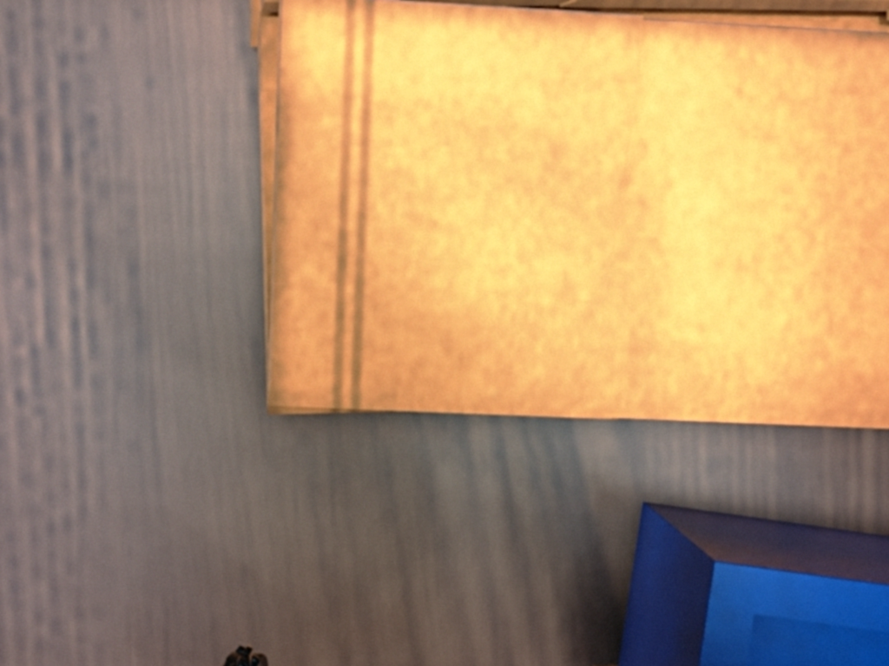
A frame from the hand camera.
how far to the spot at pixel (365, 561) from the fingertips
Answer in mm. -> 69 millimetres
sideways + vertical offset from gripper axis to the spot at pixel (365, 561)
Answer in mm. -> Left by 17 millimetres, down by 22 millimetres
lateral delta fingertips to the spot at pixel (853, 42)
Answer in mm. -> Right by 87 millimetres
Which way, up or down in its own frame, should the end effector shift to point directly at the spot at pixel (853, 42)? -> Up
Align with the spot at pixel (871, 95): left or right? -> Right
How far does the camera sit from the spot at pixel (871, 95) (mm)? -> 145 millimetres
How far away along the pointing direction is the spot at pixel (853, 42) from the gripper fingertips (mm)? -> 87 millimetres
